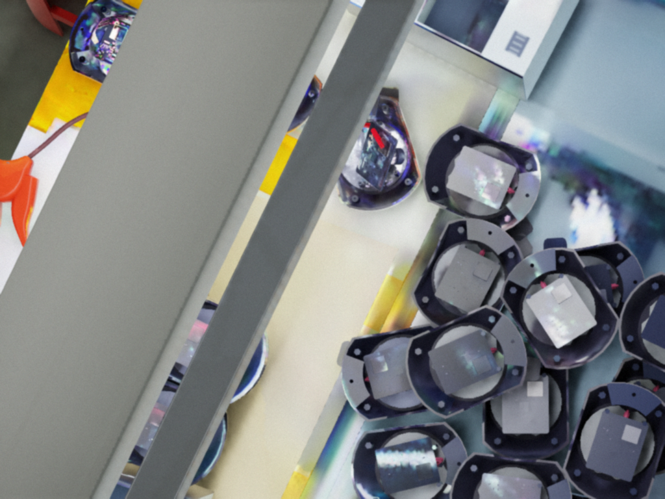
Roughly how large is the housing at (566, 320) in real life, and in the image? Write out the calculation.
Physical size ≈ 10.5 cm
Opposite edges: (526, 257), (592, 359)
Apparent size = √((592 − 526)² + (359 − 257)²) = 121 px
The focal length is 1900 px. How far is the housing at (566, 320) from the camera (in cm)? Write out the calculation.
Depth = focal length × physical size / apparent size = 1900 × 10.5 / 121 = 164.9 cm
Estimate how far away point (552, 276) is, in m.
1.653
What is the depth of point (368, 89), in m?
0.801
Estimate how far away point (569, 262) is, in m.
1.649
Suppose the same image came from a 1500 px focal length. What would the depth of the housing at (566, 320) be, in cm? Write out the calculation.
Depth = focal length × physical size / apparent size = 1500 × 10.5 / 121 = 130.2 cm
